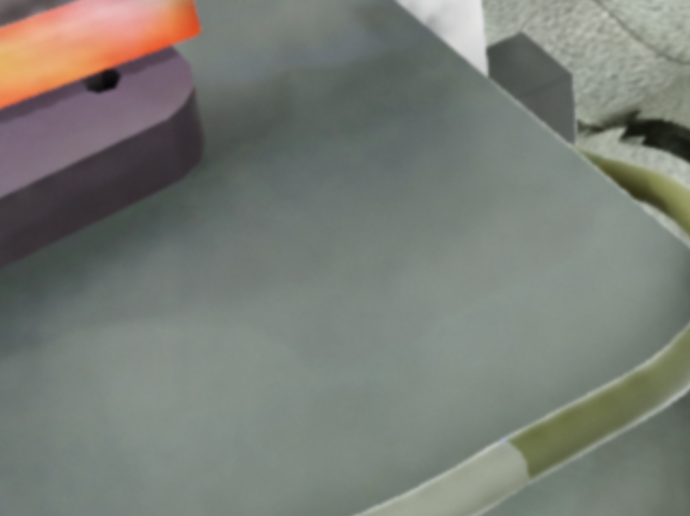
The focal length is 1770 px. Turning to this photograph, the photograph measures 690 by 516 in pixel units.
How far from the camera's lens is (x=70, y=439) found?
0.234m

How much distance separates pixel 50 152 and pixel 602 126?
1.281 ft

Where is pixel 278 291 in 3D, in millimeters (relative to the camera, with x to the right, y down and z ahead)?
(-9, 5, 250)

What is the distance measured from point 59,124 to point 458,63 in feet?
0.211

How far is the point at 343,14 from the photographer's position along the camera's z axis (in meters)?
0.293

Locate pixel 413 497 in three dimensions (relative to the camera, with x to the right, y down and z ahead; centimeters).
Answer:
(0.7, 2.5, 18.2)

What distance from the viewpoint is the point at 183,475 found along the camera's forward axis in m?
0.228

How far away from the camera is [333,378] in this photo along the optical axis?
23.8cm

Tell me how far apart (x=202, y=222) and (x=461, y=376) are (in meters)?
0.049

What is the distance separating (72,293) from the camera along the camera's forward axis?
0.253 m

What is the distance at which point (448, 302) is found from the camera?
0.245 metres

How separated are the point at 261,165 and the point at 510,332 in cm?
5.1

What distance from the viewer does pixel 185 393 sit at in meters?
0.238

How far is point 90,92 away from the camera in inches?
10.40

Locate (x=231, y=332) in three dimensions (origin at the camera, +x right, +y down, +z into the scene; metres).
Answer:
(-0.016, 0.010, 0.245)

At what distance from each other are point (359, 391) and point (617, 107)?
419 millimetres

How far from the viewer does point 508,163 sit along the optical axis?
0.264 metres
